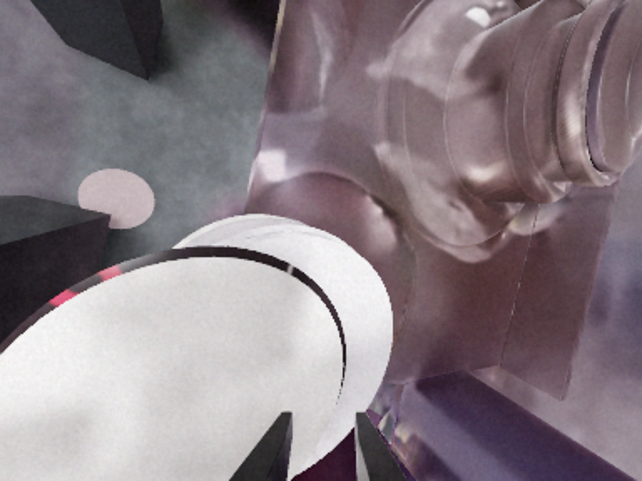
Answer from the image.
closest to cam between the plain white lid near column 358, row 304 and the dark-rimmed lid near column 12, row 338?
dark-rimmed lid
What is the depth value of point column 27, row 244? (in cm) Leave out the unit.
31.3
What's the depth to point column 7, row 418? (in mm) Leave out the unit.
90
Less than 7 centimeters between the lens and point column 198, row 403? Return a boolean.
false
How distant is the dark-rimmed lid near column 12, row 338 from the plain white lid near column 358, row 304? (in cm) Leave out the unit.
13.3
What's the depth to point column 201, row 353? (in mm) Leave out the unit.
111
